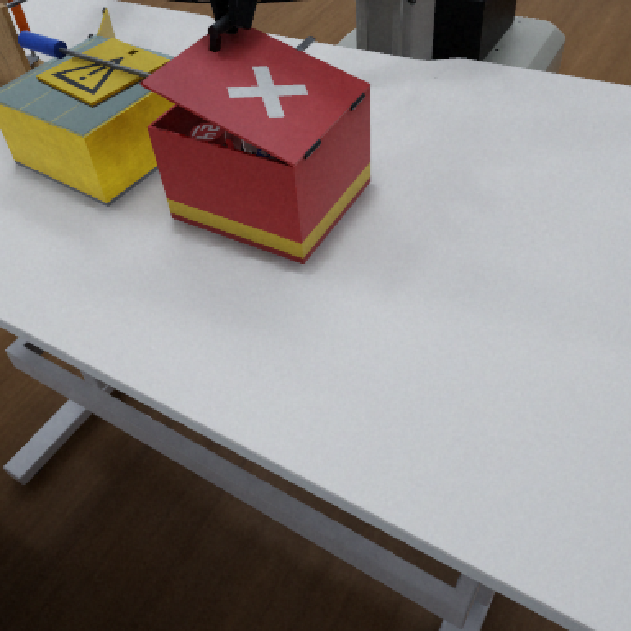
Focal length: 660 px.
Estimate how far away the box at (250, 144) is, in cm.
61.8
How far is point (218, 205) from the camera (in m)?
0.616
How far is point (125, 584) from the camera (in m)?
1.144
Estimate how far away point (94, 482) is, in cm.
129.2
